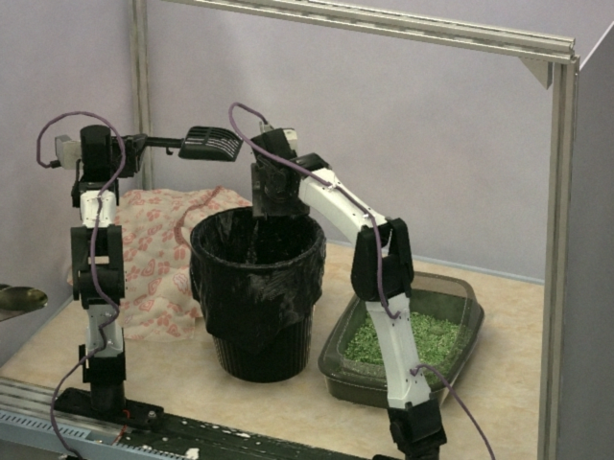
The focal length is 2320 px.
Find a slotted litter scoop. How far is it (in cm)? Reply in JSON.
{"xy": [227, 135], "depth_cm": 441.2}
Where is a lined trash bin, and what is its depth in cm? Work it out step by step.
Location: (255, 294)
Edge pixels: (190, 288), (317, 301)
Apparent size = sqrt((317 - 190)**2 + (301 - 288)**2) = 128 px
Physical size ~ 23.8 cm
Depth = focal length * physical size / apparent size = 2320 * 23.8 / 128 = 431.4 cm
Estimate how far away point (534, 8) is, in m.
4.433
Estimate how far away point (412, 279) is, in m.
3.967
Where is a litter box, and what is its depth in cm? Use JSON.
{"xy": [454, 300], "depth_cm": 450.9}
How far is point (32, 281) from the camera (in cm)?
458.0
